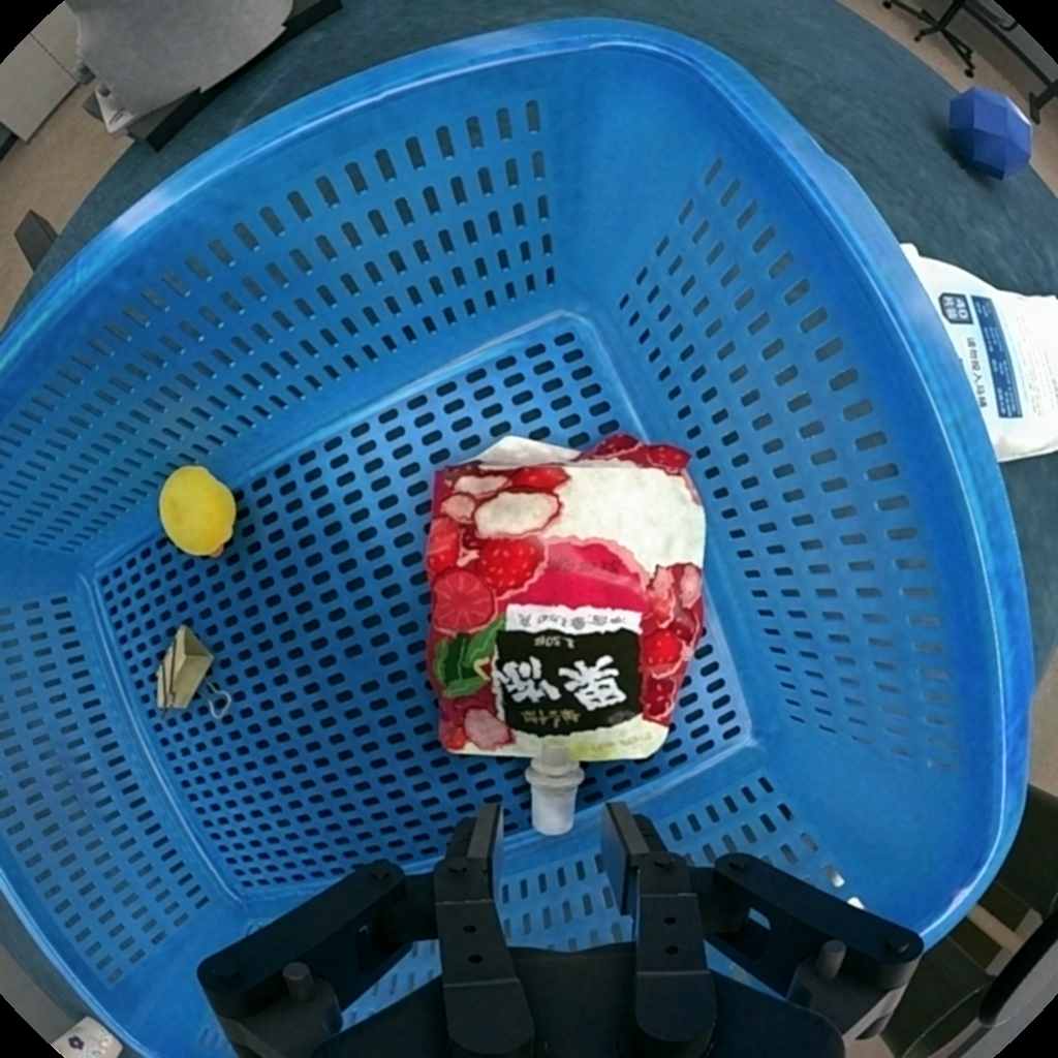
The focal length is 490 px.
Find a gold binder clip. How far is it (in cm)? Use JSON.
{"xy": [170, 692], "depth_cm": 14.2}
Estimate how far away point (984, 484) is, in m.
0.066
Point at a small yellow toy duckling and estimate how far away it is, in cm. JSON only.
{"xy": [185, 512], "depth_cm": 13.9}
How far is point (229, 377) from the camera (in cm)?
13.0
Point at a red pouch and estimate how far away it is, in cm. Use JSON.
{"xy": [589, 593], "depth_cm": 14.2}
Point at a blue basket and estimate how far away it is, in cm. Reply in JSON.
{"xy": [630, 129], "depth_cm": 9.5}
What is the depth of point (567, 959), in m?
0.065
